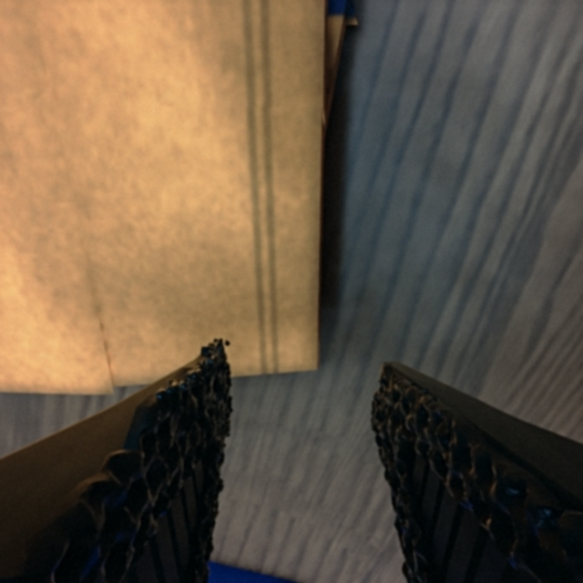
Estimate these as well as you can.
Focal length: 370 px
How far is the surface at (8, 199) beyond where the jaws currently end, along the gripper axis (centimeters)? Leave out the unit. 2.6
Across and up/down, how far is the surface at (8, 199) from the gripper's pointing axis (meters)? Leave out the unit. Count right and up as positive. [-0.074, 0.036]
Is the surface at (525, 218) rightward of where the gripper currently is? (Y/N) Y
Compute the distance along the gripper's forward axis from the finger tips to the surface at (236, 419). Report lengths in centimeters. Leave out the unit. 4.8
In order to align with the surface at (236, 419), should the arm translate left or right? left
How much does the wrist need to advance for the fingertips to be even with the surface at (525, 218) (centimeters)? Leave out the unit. 4.7
